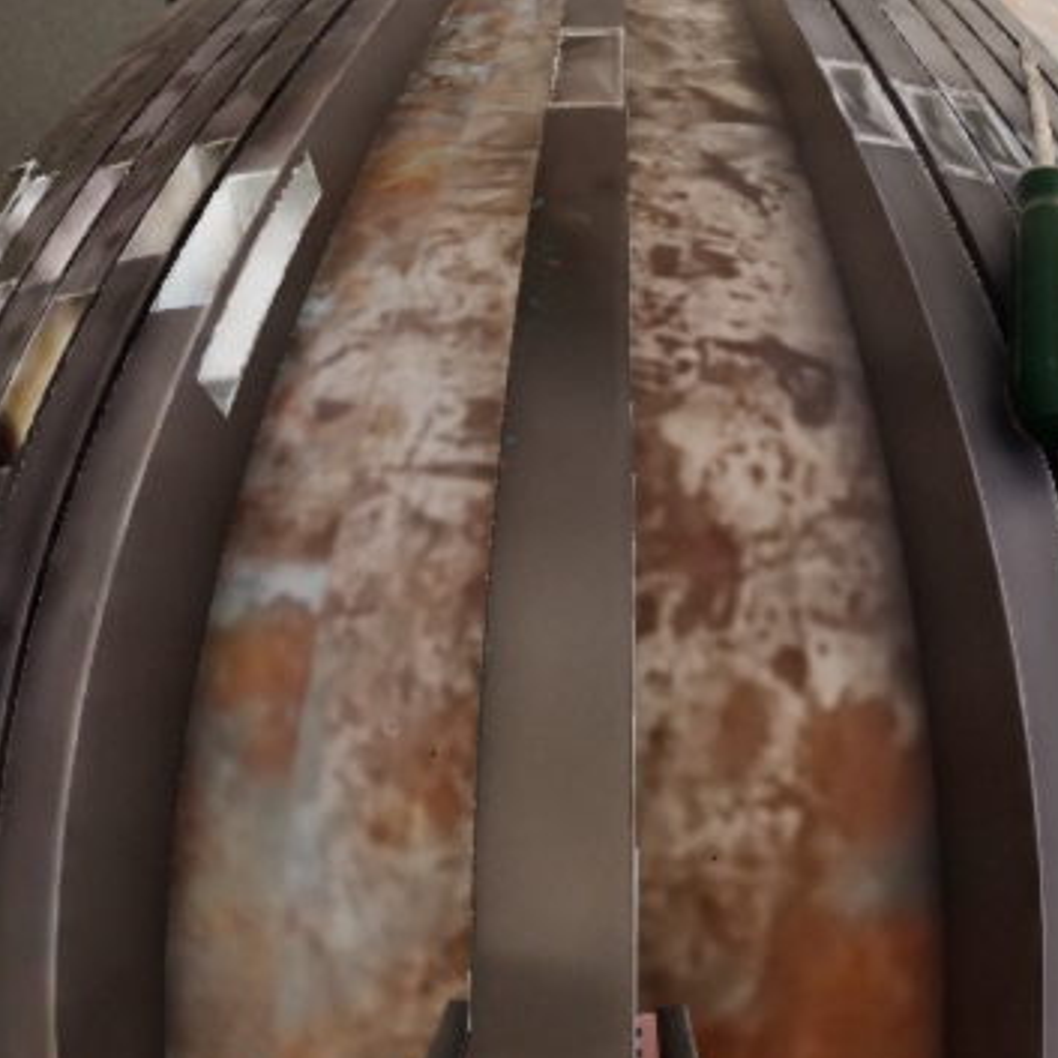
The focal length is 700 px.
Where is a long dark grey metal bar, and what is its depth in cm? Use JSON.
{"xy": [552, 534], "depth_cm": 8.9}
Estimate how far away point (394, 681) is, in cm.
13.7
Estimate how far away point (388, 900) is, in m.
0.12
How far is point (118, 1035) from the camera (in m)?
0.09
